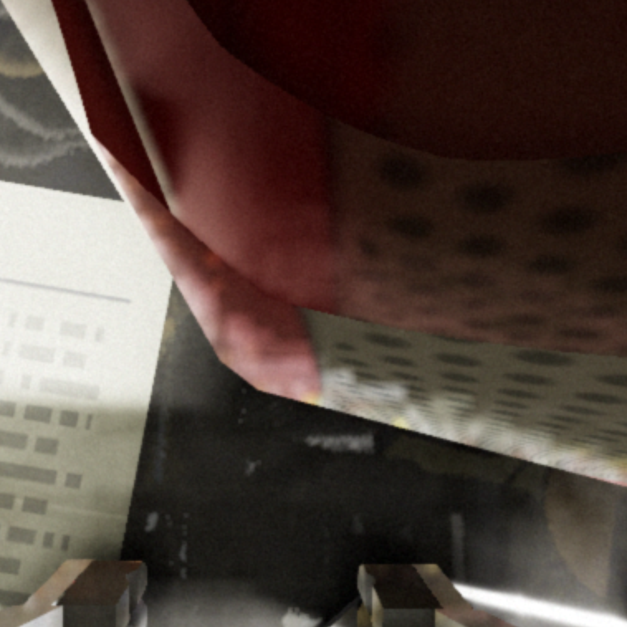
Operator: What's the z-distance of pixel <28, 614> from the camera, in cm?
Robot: Around 5.2 centimeters
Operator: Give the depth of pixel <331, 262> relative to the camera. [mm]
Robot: Around 28 millimeters
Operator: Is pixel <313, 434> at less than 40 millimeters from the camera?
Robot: No
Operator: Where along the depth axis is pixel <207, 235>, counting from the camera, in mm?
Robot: Around 33 millimeters
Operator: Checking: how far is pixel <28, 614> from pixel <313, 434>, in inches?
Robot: Around 2.2 inches
